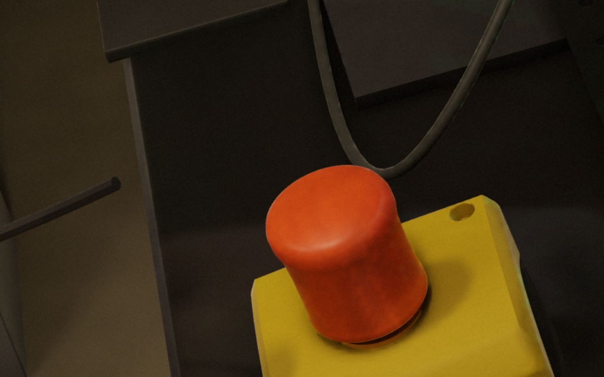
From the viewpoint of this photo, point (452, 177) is 80 centimetres away.
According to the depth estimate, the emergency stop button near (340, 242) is 63 centimetres from the camera.
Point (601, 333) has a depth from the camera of 72 centimetres.
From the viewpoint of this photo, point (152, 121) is 86 centimetres away.
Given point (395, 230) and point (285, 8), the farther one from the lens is point (285, 8).
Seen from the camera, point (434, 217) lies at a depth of 69 centimetres.
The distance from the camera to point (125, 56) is 90 centimetres.
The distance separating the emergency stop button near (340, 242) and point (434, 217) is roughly 7 centimetres.
